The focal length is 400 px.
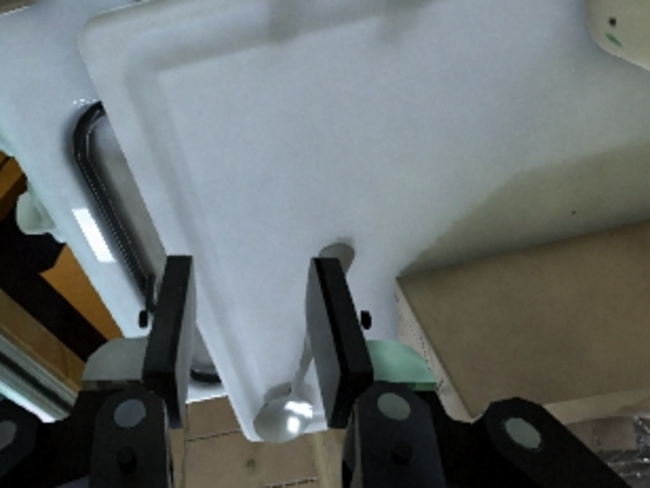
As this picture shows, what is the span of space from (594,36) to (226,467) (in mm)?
1601

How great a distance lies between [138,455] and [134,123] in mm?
123

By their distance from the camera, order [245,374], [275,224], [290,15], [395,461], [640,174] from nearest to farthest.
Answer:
[395,461]
[290,15]
[275,224]
[640,174]
[245,374]

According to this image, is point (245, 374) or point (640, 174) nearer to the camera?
point (640, 174)

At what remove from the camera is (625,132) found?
202 millimetres

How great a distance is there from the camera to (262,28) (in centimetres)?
13.7

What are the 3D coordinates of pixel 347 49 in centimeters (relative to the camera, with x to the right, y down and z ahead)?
(0.4, -7.1, 14.8)

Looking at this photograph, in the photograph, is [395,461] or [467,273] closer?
[395,461]

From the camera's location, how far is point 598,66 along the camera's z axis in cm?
18.0

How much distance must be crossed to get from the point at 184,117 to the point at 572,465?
0.470ft

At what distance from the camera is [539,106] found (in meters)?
0.184

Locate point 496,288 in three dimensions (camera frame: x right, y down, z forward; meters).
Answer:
(0.073, 0.020, 0.212)

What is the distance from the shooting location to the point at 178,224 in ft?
0.569

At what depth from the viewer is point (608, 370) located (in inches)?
7.00

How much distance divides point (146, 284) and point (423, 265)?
16.2cm

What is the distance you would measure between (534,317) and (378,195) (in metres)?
0.083

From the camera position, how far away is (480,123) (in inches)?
7.15

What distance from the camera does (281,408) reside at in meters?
0.278

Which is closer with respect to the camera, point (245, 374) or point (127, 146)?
point (127, 146)

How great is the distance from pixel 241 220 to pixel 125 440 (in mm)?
126

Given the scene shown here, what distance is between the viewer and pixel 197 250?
7.34 inches

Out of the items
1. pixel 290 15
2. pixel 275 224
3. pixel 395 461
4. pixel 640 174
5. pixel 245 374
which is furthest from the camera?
pixel 245 374

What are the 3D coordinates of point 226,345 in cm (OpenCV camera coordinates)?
(-6.2, 5.9, 23.0)
